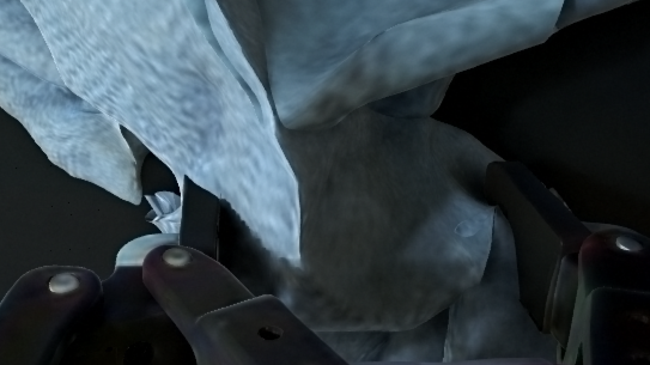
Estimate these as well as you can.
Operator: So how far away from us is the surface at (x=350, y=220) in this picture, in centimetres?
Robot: Close to 13.6 centimetres.
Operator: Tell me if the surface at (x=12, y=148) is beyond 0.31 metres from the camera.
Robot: no
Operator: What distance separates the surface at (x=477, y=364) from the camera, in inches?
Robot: The surface at (x=477, y=364) sits about 4.0 inches away.
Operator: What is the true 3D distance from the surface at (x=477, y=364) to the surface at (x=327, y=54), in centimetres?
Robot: Straight line: 5.8 centimetres.
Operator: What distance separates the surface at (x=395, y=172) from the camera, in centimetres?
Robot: 16.1 centimetres.
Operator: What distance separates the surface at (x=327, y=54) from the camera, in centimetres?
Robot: 12.8 centimetres.
